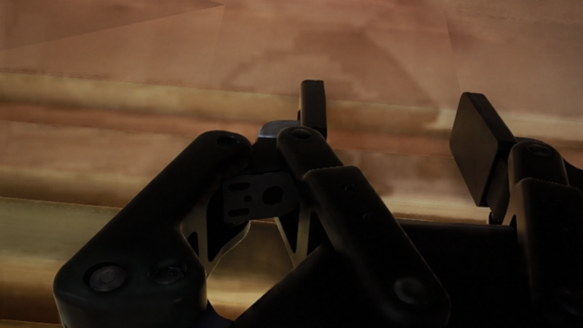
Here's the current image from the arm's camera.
- hand lateral shift for the surface at (108, 5): 11.3cm left
- hand lateral shift for the surface at (508, 36): 5.7cm right
- hand lateral shift for the surface at (443, 58): 2.7cm right
